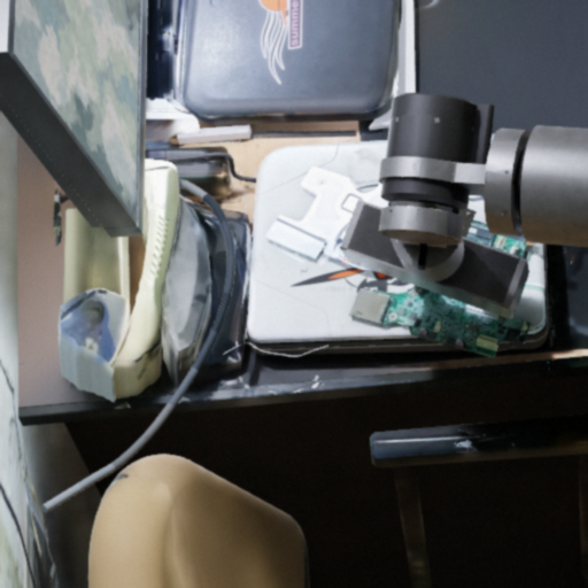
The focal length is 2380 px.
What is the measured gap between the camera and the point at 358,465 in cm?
239.0

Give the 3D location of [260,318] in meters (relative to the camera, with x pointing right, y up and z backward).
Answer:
(-0.030, -0.022, -2.103)

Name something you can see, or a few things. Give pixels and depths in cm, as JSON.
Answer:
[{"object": "grey cable", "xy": [87, 482], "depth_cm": 197.3}, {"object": "beige telephone", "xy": [164, 204], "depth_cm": 211.5}]

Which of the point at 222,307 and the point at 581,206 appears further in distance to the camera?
the point at 222,307

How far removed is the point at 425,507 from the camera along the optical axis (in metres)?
2.510

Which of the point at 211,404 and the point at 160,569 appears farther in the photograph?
the point at 211,404

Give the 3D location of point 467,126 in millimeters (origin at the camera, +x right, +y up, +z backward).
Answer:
(129, 124, -1766)

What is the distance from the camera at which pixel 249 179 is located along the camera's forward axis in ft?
7.183

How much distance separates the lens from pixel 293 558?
7.015ft

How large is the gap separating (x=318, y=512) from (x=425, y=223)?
0.814 metres

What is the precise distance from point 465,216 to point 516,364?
180 mm

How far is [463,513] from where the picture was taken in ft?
8.318

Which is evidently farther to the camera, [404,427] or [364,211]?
[404,427]

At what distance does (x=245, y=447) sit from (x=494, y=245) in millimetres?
375

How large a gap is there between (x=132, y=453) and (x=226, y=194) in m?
0.308

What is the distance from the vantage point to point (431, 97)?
175.8 cm

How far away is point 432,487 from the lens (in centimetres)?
245.8

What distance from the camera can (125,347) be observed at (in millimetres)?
2081
